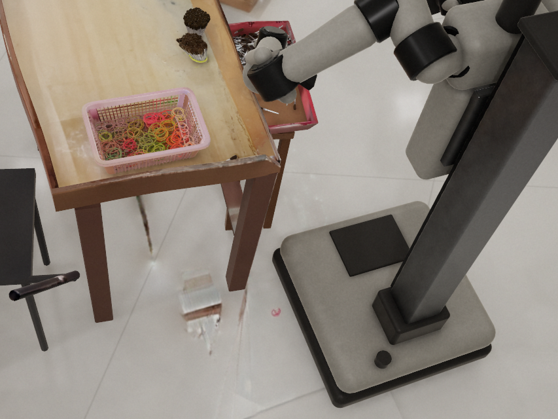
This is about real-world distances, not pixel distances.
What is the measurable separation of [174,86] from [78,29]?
0.273 m

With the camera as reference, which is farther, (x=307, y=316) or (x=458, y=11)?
(x=307, y=316)

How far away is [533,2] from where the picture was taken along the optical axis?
1335 millimetres

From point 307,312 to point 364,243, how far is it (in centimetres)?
25.7

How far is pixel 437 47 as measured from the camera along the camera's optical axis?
1363mm

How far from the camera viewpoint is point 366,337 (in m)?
2.092

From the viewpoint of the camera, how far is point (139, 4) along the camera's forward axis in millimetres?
1936

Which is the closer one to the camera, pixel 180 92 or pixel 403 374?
pixel 180 92

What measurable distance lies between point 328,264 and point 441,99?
77.5cm

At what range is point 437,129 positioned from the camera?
1.574 m

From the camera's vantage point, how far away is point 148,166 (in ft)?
5.539

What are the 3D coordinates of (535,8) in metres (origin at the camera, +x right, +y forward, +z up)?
(0.434, 1.351, 0.341)

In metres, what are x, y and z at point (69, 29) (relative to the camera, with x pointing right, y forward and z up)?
(-0.484, 1.866, 0.415)

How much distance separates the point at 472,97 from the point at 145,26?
2.708 feet

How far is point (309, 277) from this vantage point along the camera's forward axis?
2168 millimetres

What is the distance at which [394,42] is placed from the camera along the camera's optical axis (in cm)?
140.7
